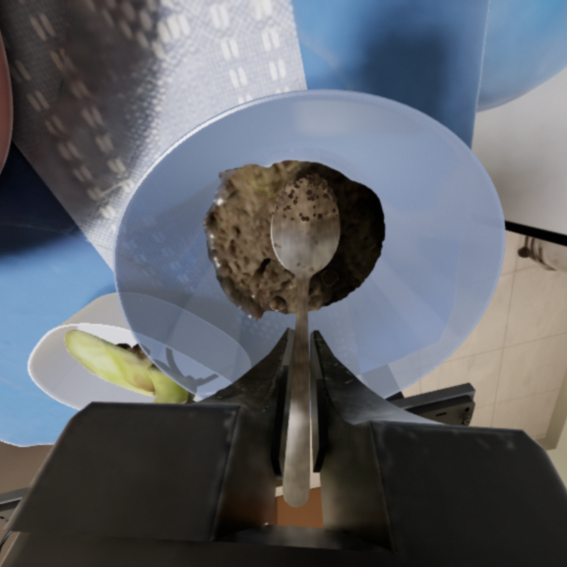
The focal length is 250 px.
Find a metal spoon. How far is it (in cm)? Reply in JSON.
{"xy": [296, 227], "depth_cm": 15.6}
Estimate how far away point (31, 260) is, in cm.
18.2
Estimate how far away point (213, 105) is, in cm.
14.4
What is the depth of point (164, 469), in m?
0.027
